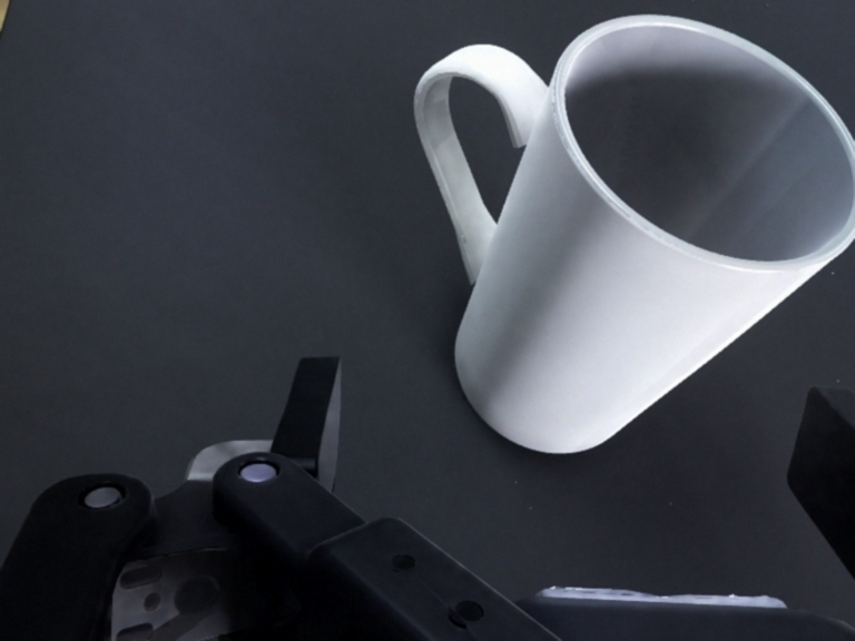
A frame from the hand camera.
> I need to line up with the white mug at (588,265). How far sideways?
0.6 in to the right
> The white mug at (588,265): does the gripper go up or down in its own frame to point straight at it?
Up
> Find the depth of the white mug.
Roughly 8.4 in
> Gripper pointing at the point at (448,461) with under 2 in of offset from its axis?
No
